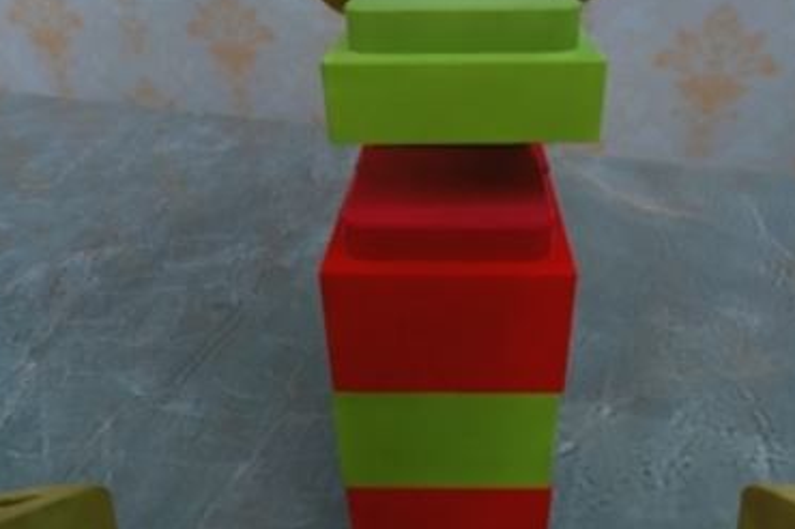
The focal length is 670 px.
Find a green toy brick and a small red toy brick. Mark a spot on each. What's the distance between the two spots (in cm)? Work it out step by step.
Green toy brick: at (503, 444), depth ≈ 9.7 cm
Small red toy brick: at (499, 265), depth ≈ 8.3 cm
Difference across the image ≈ 2.5 cm
Depth difference = 9.7 - 8.3 = 1.4 cm
Straight-line distance = √(difference across the image² + depth difference²) = √(2.5² + 1.4²) = 2.9 cm
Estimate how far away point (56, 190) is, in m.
0.287
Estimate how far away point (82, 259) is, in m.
0.238
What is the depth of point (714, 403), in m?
0.176
